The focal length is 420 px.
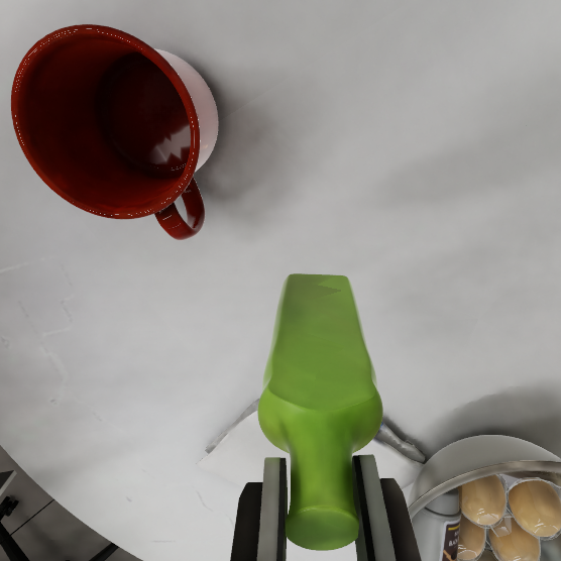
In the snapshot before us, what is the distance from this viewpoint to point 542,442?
0.39 m

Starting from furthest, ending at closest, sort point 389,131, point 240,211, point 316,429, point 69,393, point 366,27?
point 69,393 > point 240,211 > point 389,131 > point 366,27 > point 316,429

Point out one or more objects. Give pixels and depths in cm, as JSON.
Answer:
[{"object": "red cup", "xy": [94, 118], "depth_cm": 28.2}]

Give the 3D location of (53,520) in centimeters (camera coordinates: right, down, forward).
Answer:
(-83.1, 88.5, 163.5)

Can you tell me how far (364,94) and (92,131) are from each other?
0.18m

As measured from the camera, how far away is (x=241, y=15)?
259 millimetres

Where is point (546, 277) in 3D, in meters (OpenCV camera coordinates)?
(0.209, -0.002, 0.320)

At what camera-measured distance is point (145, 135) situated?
0.955 feet

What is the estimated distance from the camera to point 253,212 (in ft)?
1.02

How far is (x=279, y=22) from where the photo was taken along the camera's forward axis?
25.9cm

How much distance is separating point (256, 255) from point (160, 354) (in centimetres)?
12.6

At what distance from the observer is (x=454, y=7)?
0.816ft

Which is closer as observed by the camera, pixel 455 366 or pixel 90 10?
pixel 90 10

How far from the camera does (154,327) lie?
0.36 m

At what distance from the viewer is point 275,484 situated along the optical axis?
117 mm

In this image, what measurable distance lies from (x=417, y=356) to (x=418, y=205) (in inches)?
5.26

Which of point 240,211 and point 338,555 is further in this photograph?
point 338,555
